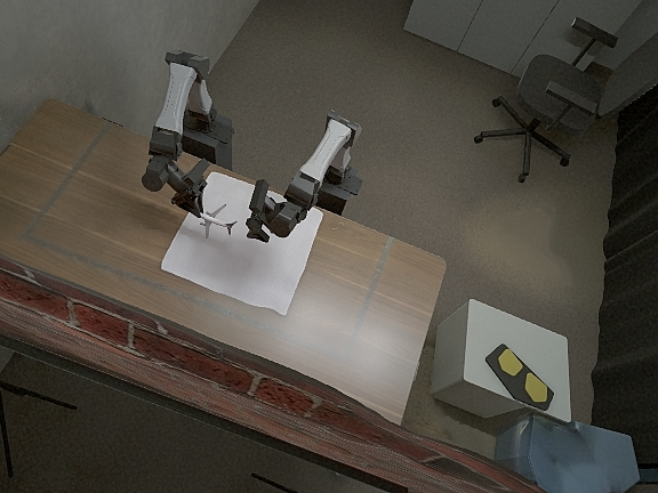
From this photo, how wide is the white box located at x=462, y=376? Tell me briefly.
roughly 2.0 ft
